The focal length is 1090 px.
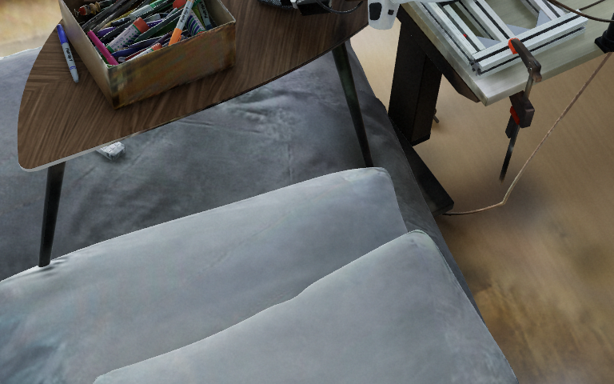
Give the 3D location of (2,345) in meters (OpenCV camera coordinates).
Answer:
(-0.556, 0.280, 1.987)

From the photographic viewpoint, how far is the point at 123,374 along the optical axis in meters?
1.84

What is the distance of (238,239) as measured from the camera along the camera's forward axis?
205.9cm

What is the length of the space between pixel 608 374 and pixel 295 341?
1.15m

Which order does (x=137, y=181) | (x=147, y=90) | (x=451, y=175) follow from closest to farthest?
1. (x=147, y=90)
2. (x=137, y=181)
3. (x=451, y=175)

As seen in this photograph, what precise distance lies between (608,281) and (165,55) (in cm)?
152.1

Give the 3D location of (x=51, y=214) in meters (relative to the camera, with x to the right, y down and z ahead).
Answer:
(-0.461, 0.041, 1.962)

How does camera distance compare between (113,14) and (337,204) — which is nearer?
(113,14)

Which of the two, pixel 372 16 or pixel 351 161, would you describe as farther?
pixel 351 161

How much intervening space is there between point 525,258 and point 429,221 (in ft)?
1.78

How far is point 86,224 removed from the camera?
2260 mm

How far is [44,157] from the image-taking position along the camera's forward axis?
5.777ft

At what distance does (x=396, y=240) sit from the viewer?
6.489 feet

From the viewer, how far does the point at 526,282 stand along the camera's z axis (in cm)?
280.6

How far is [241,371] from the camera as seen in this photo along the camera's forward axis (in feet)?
5.95

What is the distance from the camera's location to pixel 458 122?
3.09m

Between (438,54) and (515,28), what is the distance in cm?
16.5

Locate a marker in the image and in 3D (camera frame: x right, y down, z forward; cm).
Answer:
[70,58], at (-40.7, -22.9, 187.2)

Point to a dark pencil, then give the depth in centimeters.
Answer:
(103, 16), 187.5 centimeters
